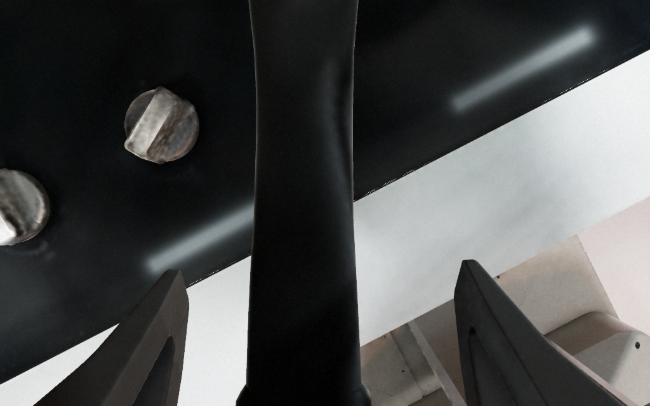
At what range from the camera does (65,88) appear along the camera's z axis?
0.31m

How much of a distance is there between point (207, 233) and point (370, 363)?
65.0cm

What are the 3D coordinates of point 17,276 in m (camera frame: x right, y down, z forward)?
(-0.176, 0.042, 0.314)

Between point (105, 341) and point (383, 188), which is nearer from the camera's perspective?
point (105, 341)

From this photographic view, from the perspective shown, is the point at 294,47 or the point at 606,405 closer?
the point at 606,405

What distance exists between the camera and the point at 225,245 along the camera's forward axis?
1.030 feet

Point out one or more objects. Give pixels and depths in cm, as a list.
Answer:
- cooktop knob [171, 121]: 28.2 cm

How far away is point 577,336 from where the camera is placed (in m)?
0.84

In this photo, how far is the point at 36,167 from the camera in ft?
1.02

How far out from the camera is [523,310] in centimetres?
89.6

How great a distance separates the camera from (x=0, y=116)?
0.31 meters

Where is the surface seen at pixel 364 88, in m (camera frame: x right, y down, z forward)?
(0.022, -0.065, 0.309)

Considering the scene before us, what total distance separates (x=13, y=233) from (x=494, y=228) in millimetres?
265

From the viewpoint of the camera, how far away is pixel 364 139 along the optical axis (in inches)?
12.24

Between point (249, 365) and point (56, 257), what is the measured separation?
21.6 centimetres

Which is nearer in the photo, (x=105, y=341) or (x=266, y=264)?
(x=105, y=341)

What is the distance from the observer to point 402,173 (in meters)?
0.31

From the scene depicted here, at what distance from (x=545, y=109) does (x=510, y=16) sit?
0.189ft
